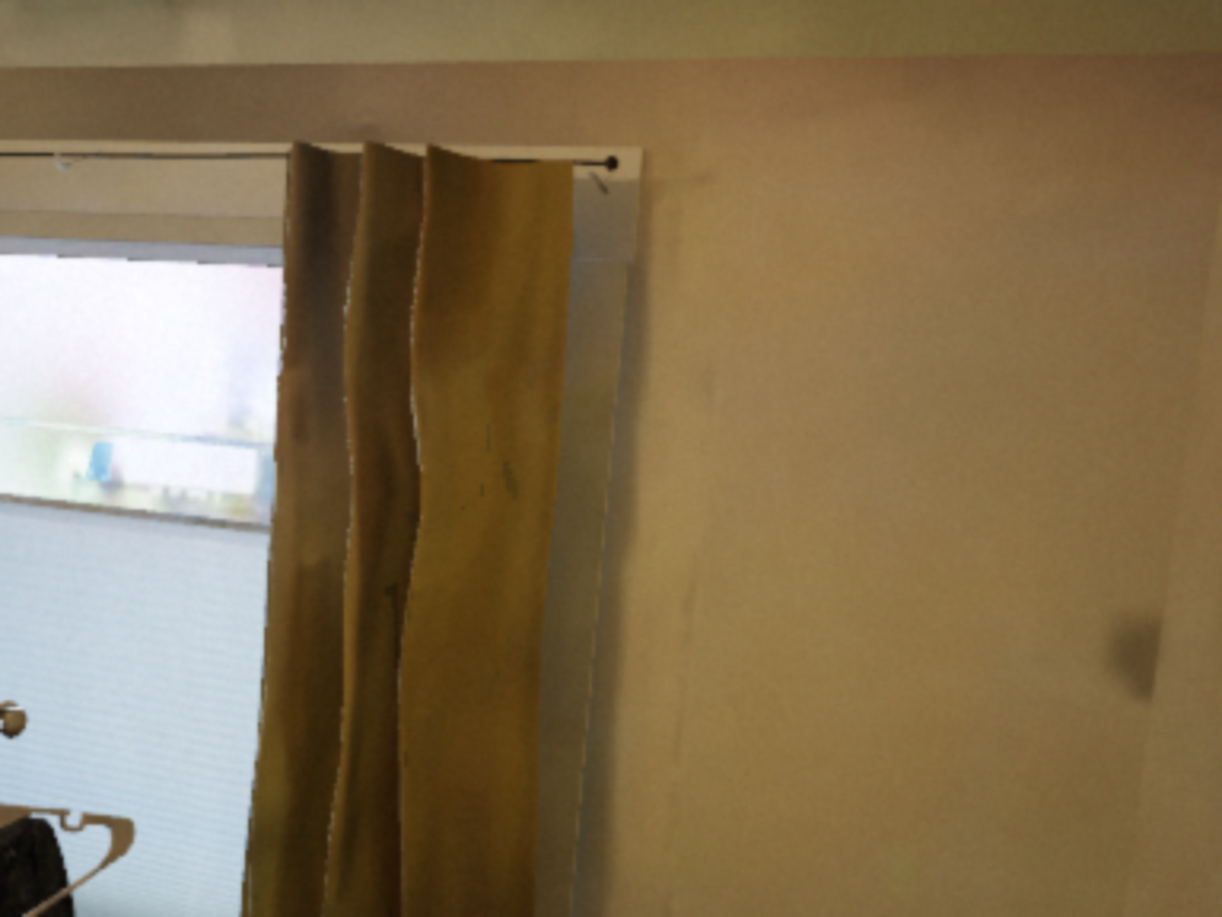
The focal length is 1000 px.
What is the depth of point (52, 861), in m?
1.072
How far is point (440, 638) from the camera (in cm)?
160.0
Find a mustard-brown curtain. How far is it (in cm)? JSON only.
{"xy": [386, 829], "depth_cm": 168.3}
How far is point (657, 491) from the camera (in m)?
1.715
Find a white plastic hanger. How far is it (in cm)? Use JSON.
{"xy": [125, 829], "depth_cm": 114.0}
